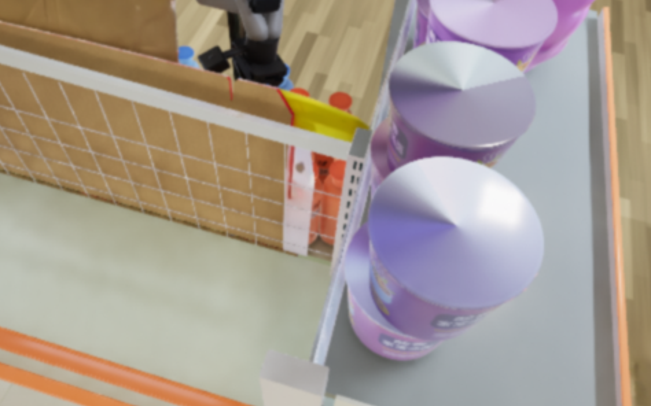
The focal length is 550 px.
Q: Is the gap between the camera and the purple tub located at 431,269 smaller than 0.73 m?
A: Yes.
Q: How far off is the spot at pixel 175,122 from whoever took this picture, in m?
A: 0.912 m.
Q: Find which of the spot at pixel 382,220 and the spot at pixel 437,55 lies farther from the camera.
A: The spot at pixel 437,55.
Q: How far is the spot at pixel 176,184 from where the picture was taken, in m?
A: 1.029 m.
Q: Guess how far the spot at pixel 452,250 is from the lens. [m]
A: 0.410 m.
